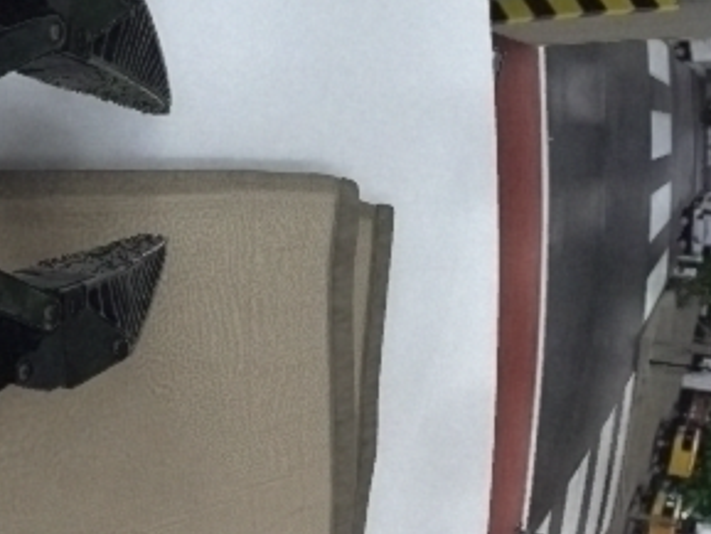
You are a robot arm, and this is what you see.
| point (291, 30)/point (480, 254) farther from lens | Point (480, 254). |
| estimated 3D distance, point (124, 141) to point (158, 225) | 3.5 cm. |
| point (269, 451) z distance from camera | 27.7 cm. |
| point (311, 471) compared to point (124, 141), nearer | Point (124, 141). |
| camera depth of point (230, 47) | 23.9 cm. |
